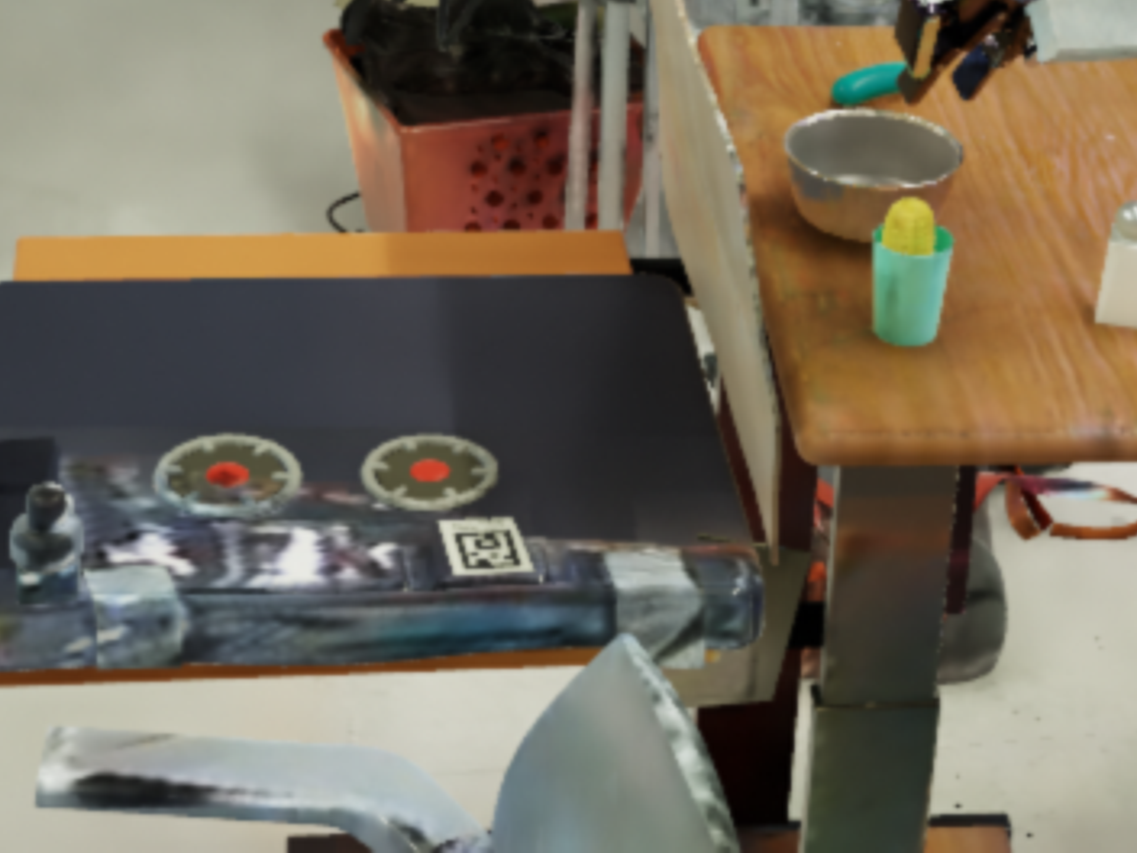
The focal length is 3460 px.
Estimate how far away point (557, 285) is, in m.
2.37
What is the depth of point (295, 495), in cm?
210.8
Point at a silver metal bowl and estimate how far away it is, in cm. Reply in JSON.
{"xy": [886, 147], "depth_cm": 232.3}
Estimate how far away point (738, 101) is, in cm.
242.8
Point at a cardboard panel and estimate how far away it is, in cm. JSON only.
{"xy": [712, 250], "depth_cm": 227.9}
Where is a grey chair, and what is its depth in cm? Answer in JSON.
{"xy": [634, 799], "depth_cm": 168.2}
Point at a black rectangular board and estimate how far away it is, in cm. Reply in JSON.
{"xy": [486, 528], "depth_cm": 209.0}
